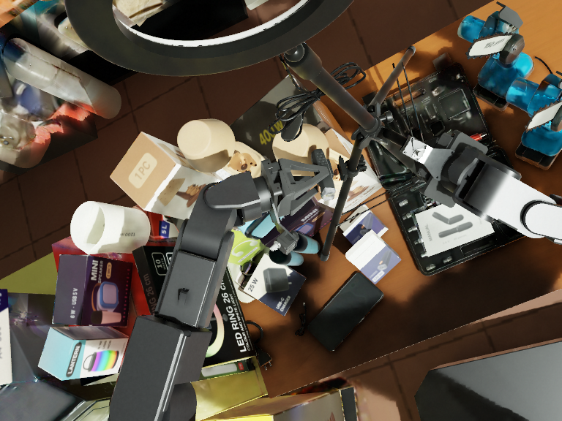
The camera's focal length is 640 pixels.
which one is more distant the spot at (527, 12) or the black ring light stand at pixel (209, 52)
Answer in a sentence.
The spot at (527, 12) is further away.
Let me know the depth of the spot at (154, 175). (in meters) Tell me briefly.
About 1.11 metres.
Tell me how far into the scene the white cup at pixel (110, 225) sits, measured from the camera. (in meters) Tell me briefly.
Maybe 1.23 metres.
